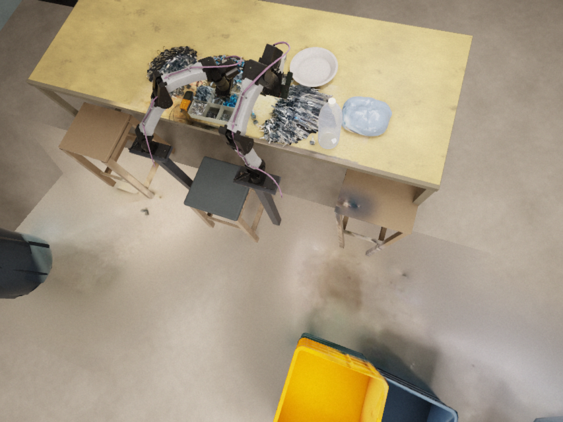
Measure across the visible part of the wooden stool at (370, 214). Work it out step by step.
Real size ≈ 42.9 cm
Edges: (335, 206), (413, 226)
Apparent size = √((413 − 335)² + (226 − 206)²) = 81 px
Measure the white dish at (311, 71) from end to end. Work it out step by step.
Real size ≈ 26.0 cm
Edges: (289, 66), (337, 66)
Apparent size = 337 − 289 = 48 px
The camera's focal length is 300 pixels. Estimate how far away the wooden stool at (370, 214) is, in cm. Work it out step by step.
Distance = focal length × real size ÷ apparent size = 300 × 42.9 ÷ 81 = 158.9 cm
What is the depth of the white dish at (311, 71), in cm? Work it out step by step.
Distance = focal length × real size ÷ apparent size = 300 × 26.0 ÷ 48 = 162.5 cm
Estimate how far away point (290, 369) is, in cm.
142.8
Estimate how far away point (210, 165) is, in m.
1.850
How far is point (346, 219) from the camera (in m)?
2.022
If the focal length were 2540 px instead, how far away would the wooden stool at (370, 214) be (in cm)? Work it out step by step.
Distance = focal length × real size ÷ apparent size = 2540 × 42.9 ÷ 81 = 1345.3 cm
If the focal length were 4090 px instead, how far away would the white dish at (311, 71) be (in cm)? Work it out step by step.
Distance = focal length × real size ÷ apparent size = 4090 × 26.0 ÷ 48 = 2215.4 cm
